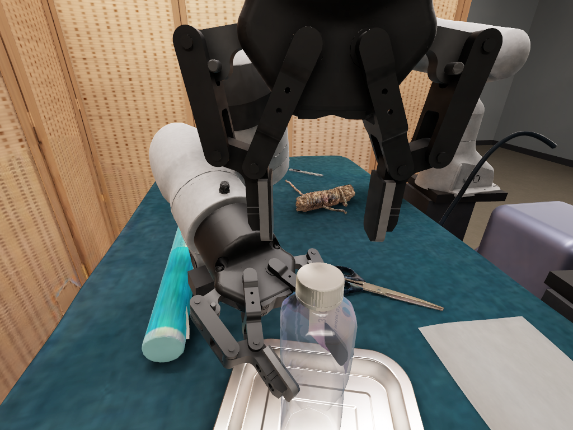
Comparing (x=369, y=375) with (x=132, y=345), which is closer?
(x=369, y=375)

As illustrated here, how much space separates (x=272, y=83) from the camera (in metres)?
0.126

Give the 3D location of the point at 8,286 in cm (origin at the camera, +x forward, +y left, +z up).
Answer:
(87.3, 85.3, -22.1)

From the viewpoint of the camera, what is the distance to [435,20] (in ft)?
0.381

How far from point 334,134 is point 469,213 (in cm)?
89.8

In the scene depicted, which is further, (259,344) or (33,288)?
(33,288)

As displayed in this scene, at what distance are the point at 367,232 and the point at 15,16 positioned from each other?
1.296m

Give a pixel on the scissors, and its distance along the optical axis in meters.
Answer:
[405, 298], 0.434 meters

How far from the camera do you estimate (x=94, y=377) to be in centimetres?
32.1

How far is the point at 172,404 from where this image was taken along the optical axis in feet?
0.971

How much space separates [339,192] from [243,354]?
0.574 metres

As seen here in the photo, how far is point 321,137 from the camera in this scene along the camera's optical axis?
156.2 cm

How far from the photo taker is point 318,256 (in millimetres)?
293

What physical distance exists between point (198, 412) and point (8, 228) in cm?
95.8

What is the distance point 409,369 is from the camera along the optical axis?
334 mm

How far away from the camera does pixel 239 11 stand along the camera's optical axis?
129.5cm

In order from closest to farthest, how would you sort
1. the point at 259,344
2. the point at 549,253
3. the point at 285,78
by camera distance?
the point at 285,78 → the point at 259,344 → the point at 549,253

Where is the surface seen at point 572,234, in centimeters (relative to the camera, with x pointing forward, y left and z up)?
(56.4, -56.8, -3.8)
